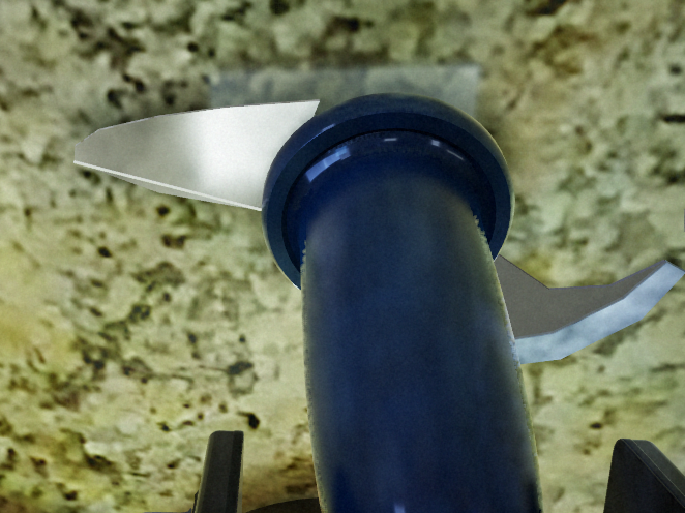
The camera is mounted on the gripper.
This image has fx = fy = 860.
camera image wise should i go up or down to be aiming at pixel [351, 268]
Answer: Up
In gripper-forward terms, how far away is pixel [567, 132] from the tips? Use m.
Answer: ~0.076m
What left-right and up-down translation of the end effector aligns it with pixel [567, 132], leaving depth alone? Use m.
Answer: 0.048m to the right and 0.058m up
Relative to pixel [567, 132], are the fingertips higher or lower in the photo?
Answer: Lower
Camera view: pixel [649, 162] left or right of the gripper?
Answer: Right
